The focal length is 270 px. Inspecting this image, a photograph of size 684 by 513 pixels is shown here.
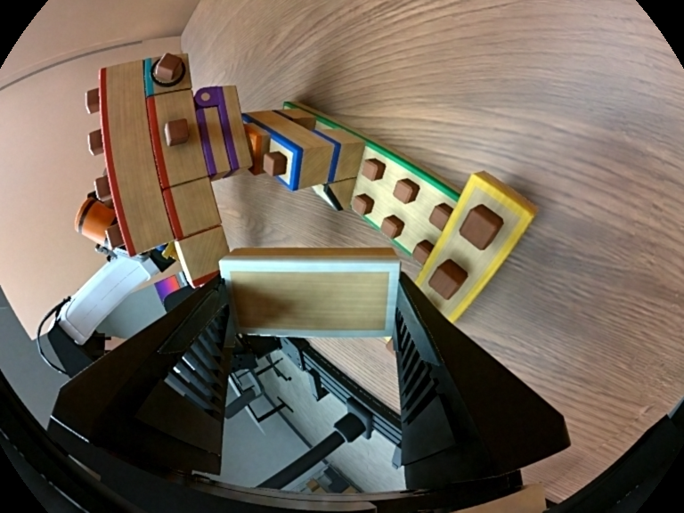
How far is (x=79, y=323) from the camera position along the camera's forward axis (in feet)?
0.778

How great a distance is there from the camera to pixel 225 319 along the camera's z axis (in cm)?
9.1

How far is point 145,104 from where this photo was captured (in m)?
0.116

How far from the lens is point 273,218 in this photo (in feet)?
1.288

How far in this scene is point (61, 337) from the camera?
20.8 centimetres

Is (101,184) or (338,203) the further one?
(338,203)

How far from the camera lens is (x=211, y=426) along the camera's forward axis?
0.071 m

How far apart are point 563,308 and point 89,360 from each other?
53.0 cm

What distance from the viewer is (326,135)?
0.600 ft

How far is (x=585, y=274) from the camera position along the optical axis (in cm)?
11.6

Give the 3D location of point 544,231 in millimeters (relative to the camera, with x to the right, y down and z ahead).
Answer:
(123, -15, 131)

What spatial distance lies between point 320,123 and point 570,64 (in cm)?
20.2

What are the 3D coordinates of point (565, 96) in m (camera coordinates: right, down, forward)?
(0.122, -0.087, 0.091)

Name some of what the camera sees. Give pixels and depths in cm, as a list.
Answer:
- flat rectangular block [353,305]: 9.3 cm
- teal-edged brick [176,72]: 12.1 cm
- green-edged baseplate [411,187]: 16.7 cm
- black-bordered slope brick [341,199]: 21.7 cm
- hinge [215,128]: 14.9 cm
- yellow-edged brick [479,207]: 9.5 cm

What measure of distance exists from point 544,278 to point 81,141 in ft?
3.225

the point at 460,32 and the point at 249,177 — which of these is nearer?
the point at 460,32

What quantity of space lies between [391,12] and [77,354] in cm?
52.7

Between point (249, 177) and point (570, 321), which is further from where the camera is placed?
point (249, 177)
